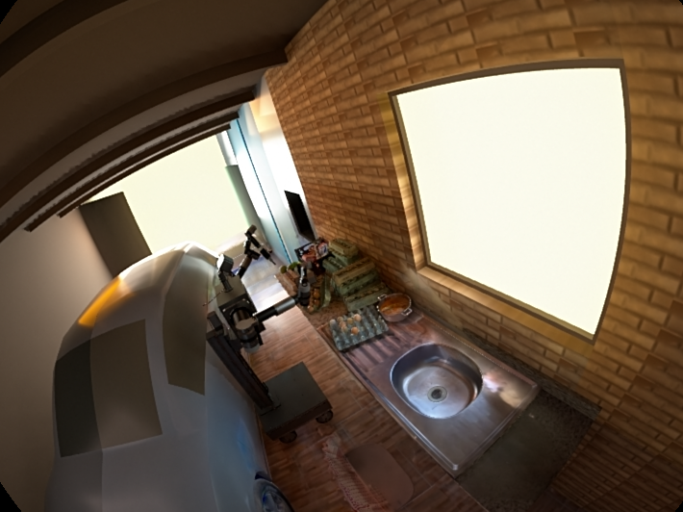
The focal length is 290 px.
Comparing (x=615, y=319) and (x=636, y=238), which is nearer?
(x=636, y=238)

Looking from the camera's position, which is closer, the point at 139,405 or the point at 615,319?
the point at 615,319

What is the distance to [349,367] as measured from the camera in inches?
55.28

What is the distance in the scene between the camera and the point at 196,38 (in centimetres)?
93.0

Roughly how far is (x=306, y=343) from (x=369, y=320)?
66.42 inches

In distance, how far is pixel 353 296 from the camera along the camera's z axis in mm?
1820

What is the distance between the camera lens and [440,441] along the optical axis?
0.91m

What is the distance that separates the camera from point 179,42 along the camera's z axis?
2.903 ft

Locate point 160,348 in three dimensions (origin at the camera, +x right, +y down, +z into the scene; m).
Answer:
(-1.109, 0.567, 1.451)

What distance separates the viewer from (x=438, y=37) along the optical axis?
2.275 feet

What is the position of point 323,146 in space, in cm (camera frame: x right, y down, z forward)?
(-11.9, -71.8, 179.5)

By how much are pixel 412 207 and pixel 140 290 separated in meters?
2.01

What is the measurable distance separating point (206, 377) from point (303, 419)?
2.554ft

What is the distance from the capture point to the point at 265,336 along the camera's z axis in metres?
3.46

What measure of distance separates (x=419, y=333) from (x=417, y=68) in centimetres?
126.7

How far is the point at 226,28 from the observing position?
0.95 m

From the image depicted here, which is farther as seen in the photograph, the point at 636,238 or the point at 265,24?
the point at 265,24
